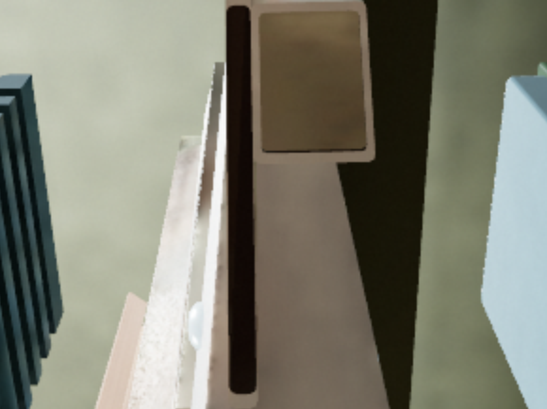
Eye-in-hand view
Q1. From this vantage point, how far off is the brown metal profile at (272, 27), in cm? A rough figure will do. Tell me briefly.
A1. Around 12 centimeters.

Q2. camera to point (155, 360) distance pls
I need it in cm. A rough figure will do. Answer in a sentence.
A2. That's 38 centimeters.

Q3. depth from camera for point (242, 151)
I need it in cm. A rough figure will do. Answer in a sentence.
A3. Its depth is about 17 centimeters.

